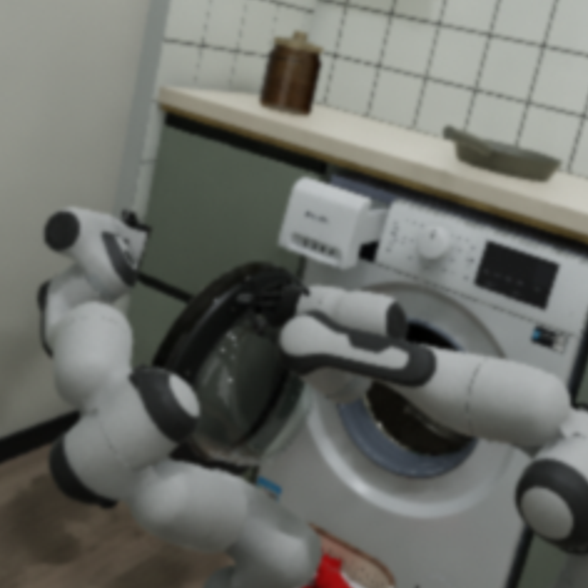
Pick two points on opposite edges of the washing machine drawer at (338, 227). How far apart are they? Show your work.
Actual size ≈ 20.3 cm
Opposite edges: (286, 210), (378, 241)
Size in the image = √((378 - 286)² + (241 - 210)²) = 97 px
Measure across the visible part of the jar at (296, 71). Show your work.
Actual size ≈ 12.8 cm
Opposite edges: (266, 66), (318, 76)
Size in the image = √((318 - 266)² + (76 - 66)²) = 53 px
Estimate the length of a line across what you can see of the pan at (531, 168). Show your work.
Actual size ≈ 22.8 cm
Opposite edges: (453, 143), (555, 174)
Size in the image = √((555 - 453)² + (174 - 143)²) = 107 px
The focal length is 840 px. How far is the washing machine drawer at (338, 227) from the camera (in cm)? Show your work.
Depth = focal length × actual size / size in the image = 840 × 20.3 / 97 = 175.8 cm
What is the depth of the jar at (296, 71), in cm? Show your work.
Depth = focal length × actual size / size in the image = 840 × 12.8 / 53 = 202.9 cm
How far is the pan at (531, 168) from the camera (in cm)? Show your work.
Depth = focal length × actual size / size in the image = 840 × 22.8 / 107 = 179.0 cm
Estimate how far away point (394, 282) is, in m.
1.728
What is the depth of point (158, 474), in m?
1.126
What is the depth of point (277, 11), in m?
2.314
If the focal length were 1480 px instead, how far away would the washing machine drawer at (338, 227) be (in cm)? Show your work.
Depth = focal length × actual size / size in the image = 1480 × 20.3 / 97 = 309.7 cm
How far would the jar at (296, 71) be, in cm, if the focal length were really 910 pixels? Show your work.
Depth = focal length × actual size / size in the image = 910 × 12.8 / 53 = 219.8 cm
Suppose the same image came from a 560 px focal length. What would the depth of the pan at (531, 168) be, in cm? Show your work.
Depth = focal length × actual size / size in the image = 560 × 22.8 / 107 = 119.3 cm
